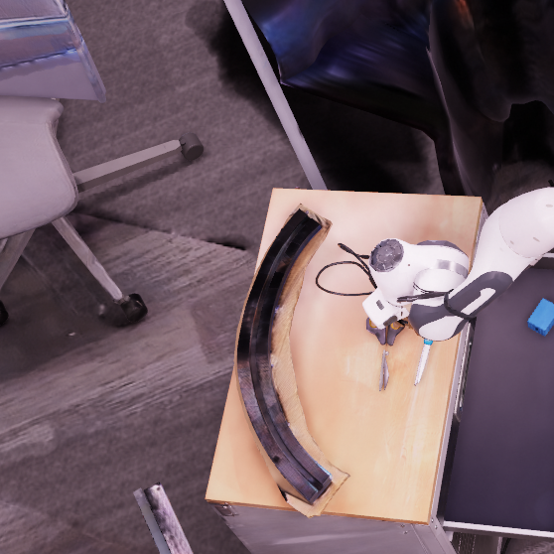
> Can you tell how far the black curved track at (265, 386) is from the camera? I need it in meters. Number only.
3.71
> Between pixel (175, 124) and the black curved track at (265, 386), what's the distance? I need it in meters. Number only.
1.68
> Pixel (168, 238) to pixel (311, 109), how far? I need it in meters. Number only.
0.53
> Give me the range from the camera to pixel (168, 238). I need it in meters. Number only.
5.07
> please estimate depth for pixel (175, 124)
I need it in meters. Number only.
5.24
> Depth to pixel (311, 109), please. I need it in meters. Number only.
5.14
